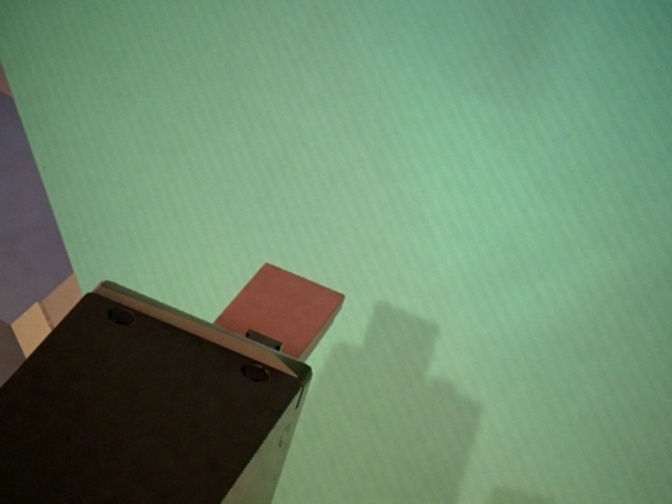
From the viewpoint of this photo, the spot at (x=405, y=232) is 721 millimetres away.
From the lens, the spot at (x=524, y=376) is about 682 millimetres away.
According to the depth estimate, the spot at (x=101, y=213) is 790 millimetres from the camera.
